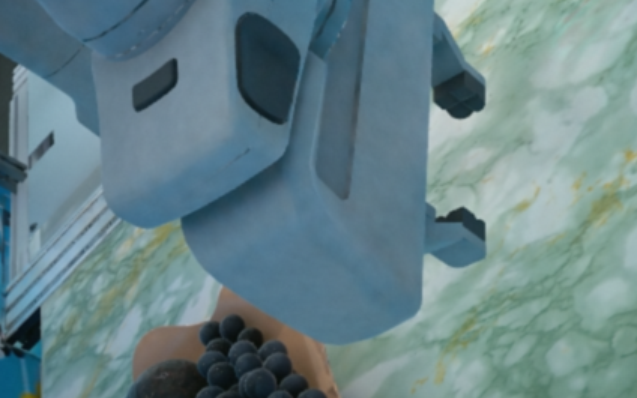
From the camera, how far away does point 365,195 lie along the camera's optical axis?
309mm

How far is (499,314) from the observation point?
0.563 metres

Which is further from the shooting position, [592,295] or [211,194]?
[592,295]

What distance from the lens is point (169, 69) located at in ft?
0.915

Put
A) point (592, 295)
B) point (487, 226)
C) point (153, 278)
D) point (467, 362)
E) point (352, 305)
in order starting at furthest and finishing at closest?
point (153, 278), point (487, 226), point (467, 362), point (592, 295), point (352, 305)

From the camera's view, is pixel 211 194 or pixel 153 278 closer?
pixel 211 194

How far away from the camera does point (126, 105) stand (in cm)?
29.5

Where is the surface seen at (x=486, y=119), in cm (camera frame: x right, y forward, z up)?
(11.6, 65.6, 5.5)

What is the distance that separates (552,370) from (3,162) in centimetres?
88.6

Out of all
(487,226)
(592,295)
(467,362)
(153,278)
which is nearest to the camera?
(592,295)

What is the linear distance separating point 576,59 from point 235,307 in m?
0.284

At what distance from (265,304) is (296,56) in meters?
0.080

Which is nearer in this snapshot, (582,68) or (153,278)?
(582,68)

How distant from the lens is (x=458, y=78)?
16.03 inches

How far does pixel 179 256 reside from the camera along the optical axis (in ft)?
2.824

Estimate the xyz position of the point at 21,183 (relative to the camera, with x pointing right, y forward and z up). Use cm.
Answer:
(-37.7, 123.7, 1.9)

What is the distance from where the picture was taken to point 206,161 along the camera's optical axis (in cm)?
26.6

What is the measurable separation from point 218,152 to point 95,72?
0.074 metres

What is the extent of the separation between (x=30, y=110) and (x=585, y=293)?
39.04 inches

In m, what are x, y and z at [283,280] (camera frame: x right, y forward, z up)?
(-0.011, 0.295, -0.025)

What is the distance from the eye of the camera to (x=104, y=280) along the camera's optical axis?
94.0 centimetres

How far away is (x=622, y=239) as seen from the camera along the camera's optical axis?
0.525m

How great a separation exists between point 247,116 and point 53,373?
722 millimetres
